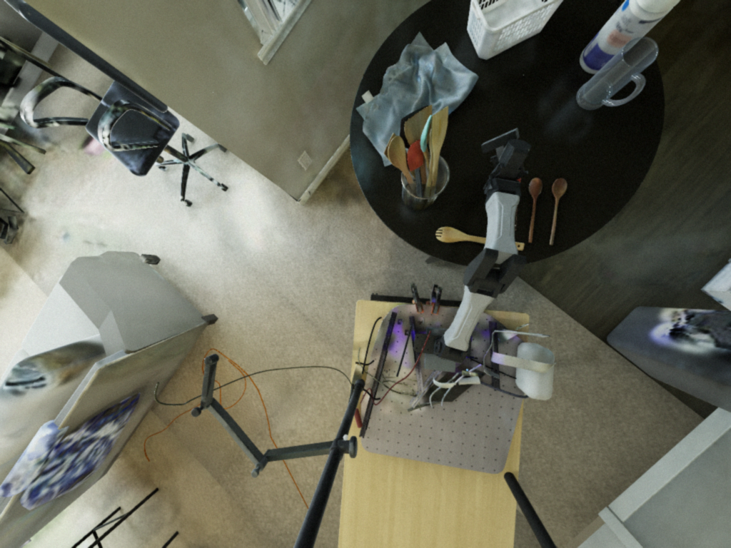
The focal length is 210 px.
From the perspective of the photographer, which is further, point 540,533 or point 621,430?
point 621,430

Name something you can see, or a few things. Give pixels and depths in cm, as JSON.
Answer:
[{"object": "office chair", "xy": [140, 133], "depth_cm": 123.6}, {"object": "clear mug", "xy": [624, 62], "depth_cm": 59.2}, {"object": "flat wooden spatula", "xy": [435, 125], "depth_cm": 55.9}, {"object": "white plastic basket", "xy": [495, 36], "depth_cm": 69.8}]

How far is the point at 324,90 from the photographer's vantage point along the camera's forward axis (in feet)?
3.640

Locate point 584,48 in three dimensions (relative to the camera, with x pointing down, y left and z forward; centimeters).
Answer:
(-78.1, -75.6, 73.6)

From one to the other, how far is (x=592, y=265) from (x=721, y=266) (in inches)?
27.22

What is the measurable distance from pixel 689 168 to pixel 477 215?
174.8 cm

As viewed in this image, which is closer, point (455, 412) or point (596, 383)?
point (455, 412)

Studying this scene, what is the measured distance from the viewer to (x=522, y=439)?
146.0cm

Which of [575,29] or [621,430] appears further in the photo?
[621,430]

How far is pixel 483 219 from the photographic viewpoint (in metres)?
0.783

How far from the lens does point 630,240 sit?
136.9 cm

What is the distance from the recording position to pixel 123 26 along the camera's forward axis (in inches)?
20.55

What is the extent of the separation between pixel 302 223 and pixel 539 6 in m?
1.511

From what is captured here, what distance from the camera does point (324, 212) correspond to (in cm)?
164.9

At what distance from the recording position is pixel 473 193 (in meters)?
0.787

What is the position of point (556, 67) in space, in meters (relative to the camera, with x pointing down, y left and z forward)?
(-0.726, -0.671, 0.748)

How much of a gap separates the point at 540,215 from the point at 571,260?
3.296 feet

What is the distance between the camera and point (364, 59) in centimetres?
118.1
